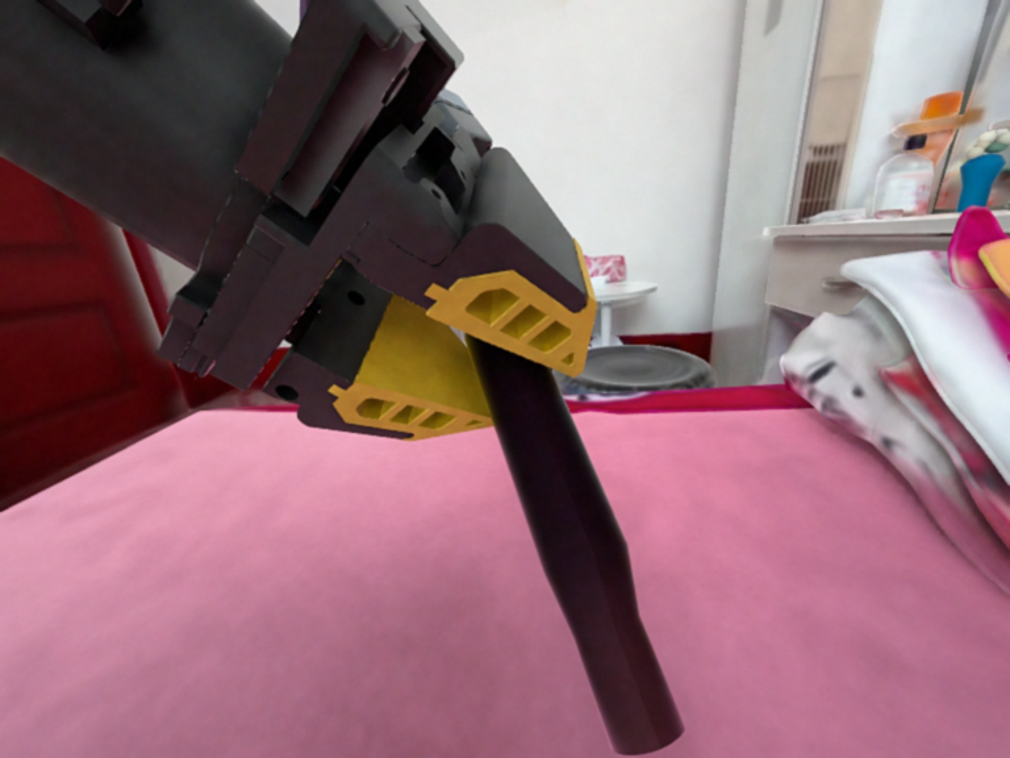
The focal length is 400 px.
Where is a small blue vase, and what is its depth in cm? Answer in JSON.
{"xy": [983, 178], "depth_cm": 75.8}
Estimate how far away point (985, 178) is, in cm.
75.7
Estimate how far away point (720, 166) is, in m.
1.577
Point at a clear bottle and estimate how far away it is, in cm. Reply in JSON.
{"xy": [893, 180], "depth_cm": 83.3}
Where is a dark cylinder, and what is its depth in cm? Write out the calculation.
Pixel: (529, 444)
Edges: (536, 550), (619, 522)
Span in the image = sqrt((619 - 536)^2 + (550 - 522)^2) = 88 px
Physical span: about 2.3 cm
Distance = focal length * physical span / span in the image = 400 * 2.3 / 88 = 10.5 cm
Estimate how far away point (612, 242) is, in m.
1.718
